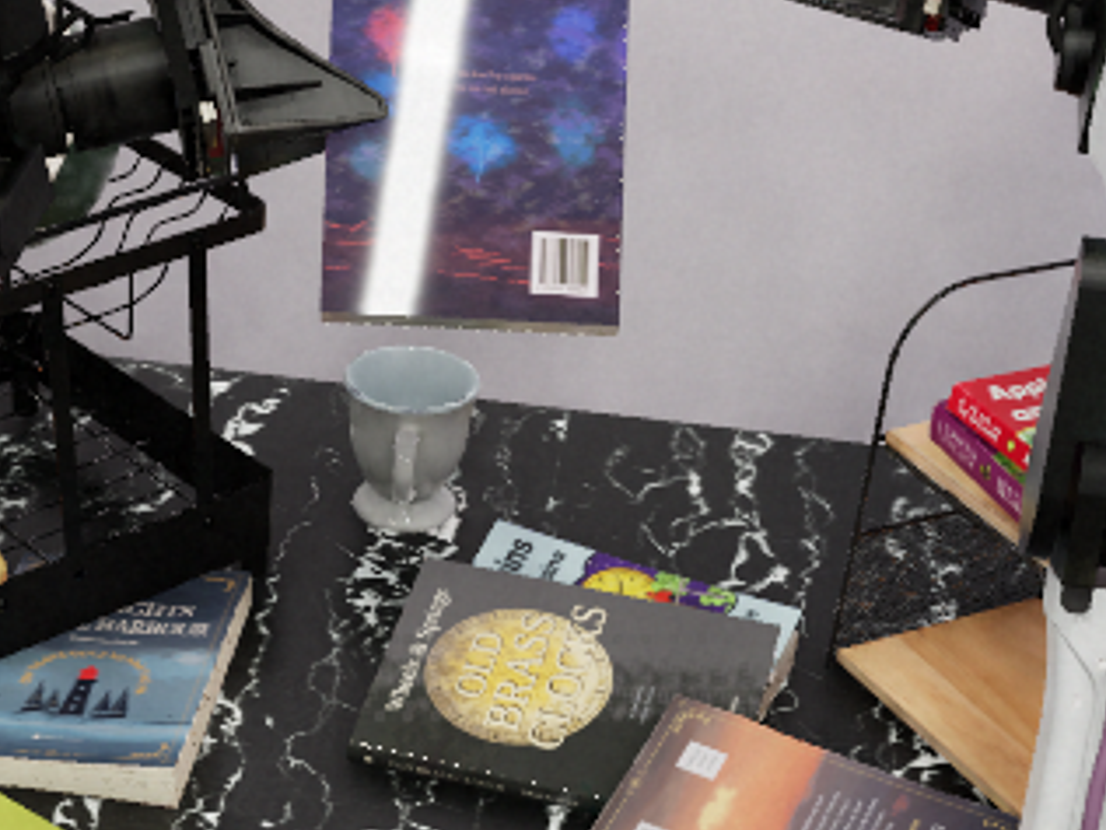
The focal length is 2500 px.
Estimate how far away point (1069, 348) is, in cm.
94.1
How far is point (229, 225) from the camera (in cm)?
141.0
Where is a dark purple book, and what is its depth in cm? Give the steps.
Location: (453, 43)
Opposite edges: (353, 129), (625, 139)
Span in pixels = sqrt((625 - 353)^2 + (139 - 129)^2) = 272 px
Actual span: about 13.7 cm
Depth = focal length * actual span / span in pixels = 2500 * 13.7 / 272 = 125.9 cm
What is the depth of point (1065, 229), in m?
1.657
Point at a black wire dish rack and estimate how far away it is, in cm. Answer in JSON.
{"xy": [103, 583], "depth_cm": 148.2}
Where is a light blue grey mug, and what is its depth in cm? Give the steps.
Location: (421, 397)
Opposite edges: (411, 346), (411, 532)
Span in pixels = 532 - 346 = 186 px
Actual span: about 12.1 cm
Depth = focal length * actual span / span in pixels = 2500 * 12.1 / 186 = 162.6 cm
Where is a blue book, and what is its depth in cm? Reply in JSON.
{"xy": [50, 723], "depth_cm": 141.0}
